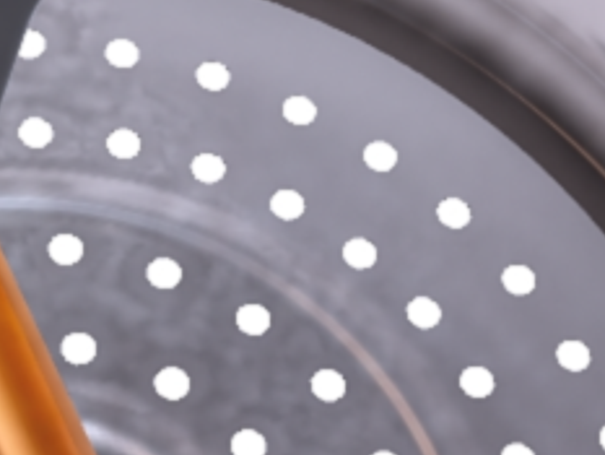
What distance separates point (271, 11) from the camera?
Approximately 48.6 centimeters.
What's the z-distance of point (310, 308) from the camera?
Approximately 46.0 centimeters.
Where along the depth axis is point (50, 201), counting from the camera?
Approximately 46.2 centimeters.
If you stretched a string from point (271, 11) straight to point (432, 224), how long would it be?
Approximately 5.2 centimeters.
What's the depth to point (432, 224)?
Approximately 47.1 centimeters.
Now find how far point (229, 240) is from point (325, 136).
Approximately 2.9 centimeters.
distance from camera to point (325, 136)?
Approximately 47.6 centimeters.
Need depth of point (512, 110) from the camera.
Approximately 48.3 centimeters.
